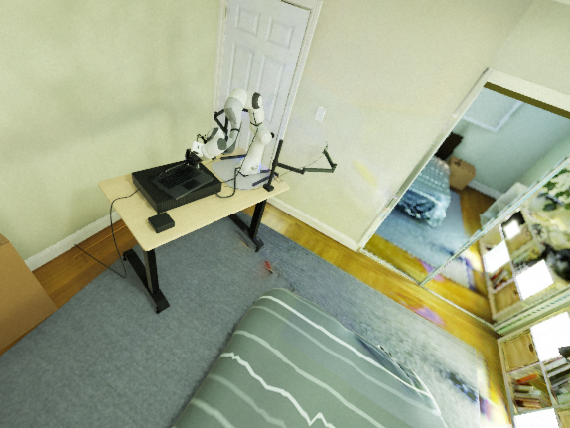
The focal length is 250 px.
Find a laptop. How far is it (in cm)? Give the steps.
Pixel: (186, 181)
Endpoints: (174, 166), (188, 192)
Apparent size = √((188 − 174)² + (192 − 166)²) = 30 px
Real size ≈ 18.8 cm
Distance = focal length × real size / apparent size = 250 × 18.8 / 30 = 156.7 cm
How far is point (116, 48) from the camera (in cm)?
176.6
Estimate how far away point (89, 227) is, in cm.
230.5
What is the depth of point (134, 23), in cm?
178.7
